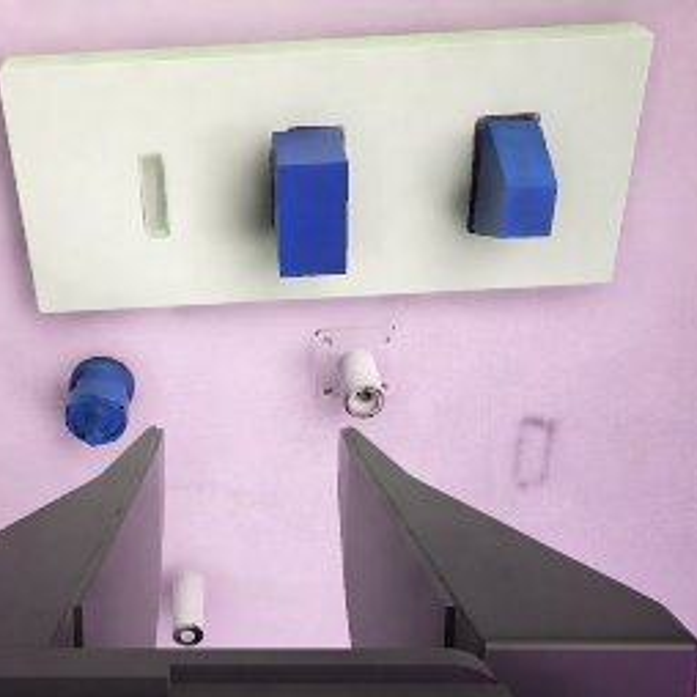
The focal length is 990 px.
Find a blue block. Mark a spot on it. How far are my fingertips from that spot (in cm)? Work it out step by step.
Where the fingertips would meet: at (251, 462), depth ≈ 16.8 cm
Blue block: at (325, 179), depth ≈ 16.9 cm
Ahead = object depth − fingertip depth = 16.9 − 16.8 = 0.1 cm
Right of the fingertips ≈ 1.3 cm
Down from the fingertips ≈ -4.8 cm
Total distance = √(ahead² + right² + down²) = √(0.1² + 1.3² + (-4.8)²) = 5.0 cm
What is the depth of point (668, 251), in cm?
20.7
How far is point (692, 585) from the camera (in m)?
0.259
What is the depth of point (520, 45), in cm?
17.5
